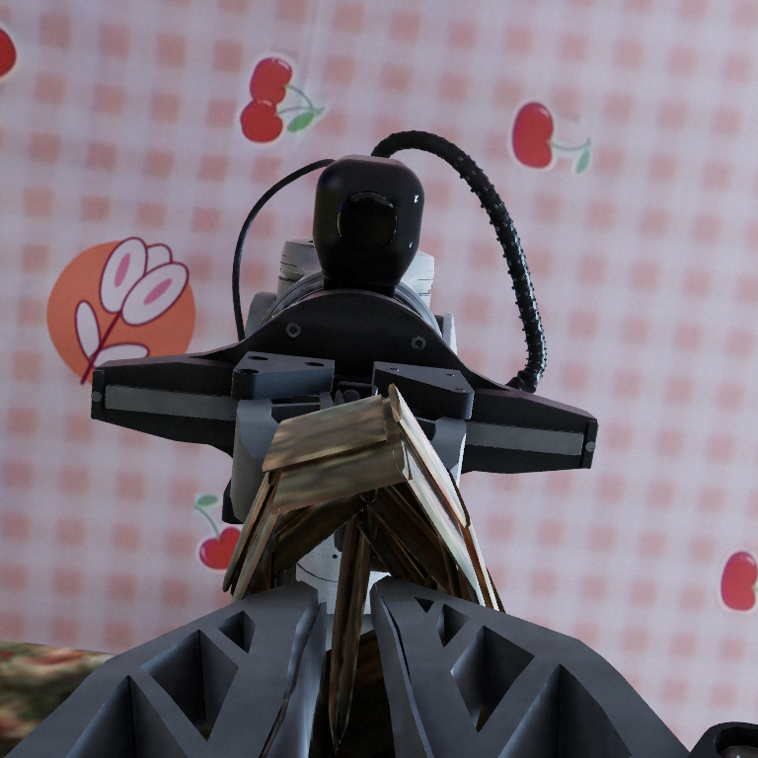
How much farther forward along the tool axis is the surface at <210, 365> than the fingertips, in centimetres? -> Approx. 11.5 cm.
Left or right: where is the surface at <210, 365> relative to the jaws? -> Left.
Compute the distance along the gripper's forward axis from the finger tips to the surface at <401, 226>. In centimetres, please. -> Approx. 13.2 cm.
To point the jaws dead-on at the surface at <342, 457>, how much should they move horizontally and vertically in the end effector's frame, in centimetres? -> Left 0.1 cm and up 2.2 cm.
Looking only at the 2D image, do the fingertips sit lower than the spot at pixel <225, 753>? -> No.
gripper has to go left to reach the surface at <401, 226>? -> No.
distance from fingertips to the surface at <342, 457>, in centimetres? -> Approx. 2.3 cm.
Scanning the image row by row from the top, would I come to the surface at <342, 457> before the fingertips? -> Yes.
